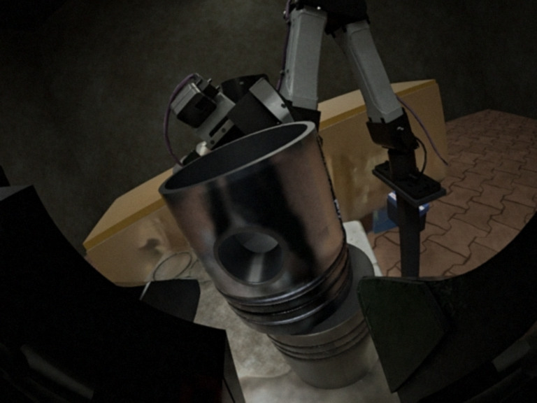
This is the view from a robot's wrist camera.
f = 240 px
From the fingertips, the distance to the silver piston at pixel <275, 260> comes to 1.7 centimetres.
From the fingertips, the distance to the surface at <238, 322> comes to 25.1 centimetres.
From the fingertips, the distance to the surface at <267, 157> comes to 6.0 centimetres.
From the fingertips, the distance to the surface at <215, 320> comes to 27.9 centimetres.
